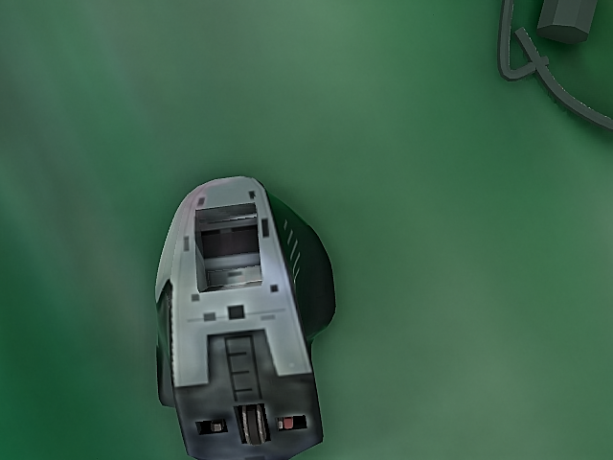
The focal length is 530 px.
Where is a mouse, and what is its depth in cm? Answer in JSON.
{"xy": [213, 336], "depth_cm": 18.7}
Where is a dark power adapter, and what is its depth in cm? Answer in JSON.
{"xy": [505, 24], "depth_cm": 23.2}
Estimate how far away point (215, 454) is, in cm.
20.9
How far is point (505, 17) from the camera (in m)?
0.23
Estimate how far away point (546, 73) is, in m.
0.23
